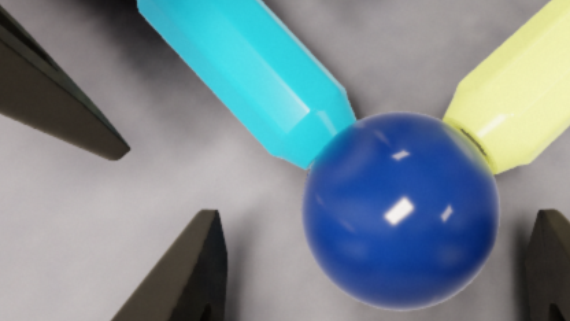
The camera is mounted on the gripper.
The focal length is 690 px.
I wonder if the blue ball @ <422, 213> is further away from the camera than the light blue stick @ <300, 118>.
nope

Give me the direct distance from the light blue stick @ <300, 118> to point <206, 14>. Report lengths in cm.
Straight line: 2.6 cm.

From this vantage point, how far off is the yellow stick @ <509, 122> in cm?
Around 11.2 cm.

